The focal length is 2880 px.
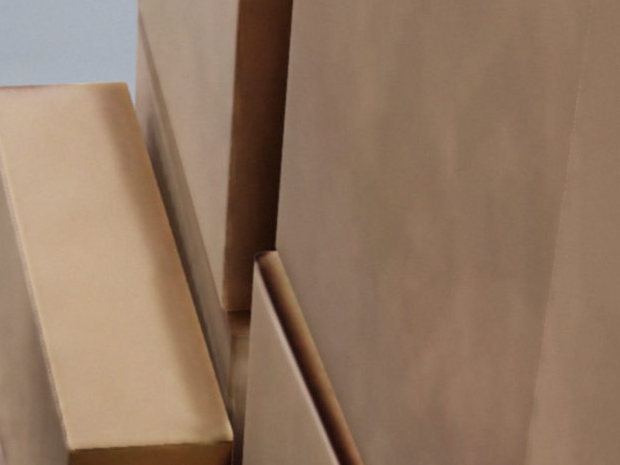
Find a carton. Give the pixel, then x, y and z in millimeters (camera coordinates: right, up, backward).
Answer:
[85,211], at (-88, 8, -1130)

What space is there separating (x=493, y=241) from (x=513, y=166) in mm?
29

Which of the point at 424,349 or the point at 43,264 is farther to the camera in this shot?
the point at 43,264

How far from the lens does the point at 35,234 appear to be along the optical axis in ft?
3.662

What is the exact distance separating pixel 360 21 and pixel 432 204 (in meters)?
0.080

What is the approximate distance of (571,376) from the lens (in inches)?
25.55

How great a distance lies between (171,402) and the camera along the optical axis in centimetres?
104.0

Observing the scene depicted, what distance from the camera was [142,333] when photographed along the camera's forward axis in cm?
107.1

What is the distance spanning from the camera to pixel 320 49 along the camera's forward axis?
2.900 feet

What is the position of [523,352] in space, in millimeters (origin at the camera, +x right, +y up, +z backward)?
(53, -30, -710)

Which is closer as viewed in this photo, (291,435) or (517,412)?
(517,412)

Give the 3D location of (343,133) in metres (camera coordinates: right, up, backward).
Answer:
(0.010, 0.030, -0.866)

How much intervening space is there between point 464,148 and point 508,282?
0.044 meters

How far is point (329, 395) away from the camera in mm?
912

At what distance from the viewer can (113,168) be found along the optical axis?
45.46 inches

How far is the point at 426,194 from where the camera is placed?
2.566ft

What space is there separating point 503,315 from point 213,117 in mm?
315

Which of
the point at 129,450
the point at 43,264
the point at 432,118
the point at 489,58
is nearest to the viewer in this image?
the point at 489,58
